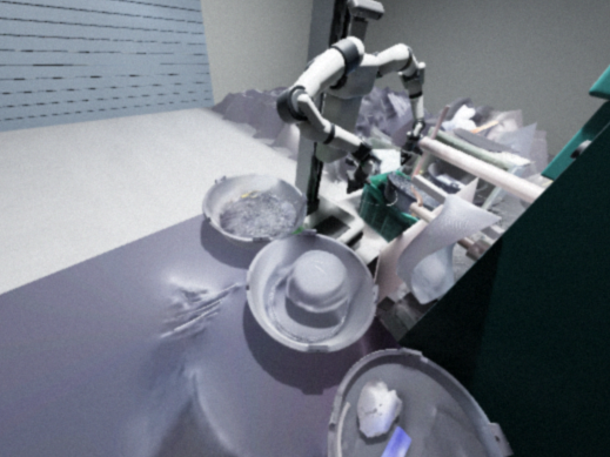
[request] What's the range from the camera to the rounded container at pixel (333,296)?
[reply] The camera is 72.5 centimeters from the rounded container at pixel (333,296).
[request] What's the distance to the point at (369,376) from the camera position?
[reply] Estimated at 57.0 centimeters.
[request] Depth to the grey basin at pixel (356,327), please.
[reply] That's 65.3 centimeters.
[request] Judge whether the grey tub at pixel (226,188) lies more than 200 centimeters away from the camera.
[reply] No
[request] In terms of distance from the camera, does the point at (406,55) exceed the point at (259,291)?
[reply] Yes
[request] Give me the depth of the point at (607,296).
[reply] Approximately 37.0 centimeters.
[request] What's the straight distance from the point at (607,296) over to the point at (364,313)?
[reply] 46.4 centimeters or so.
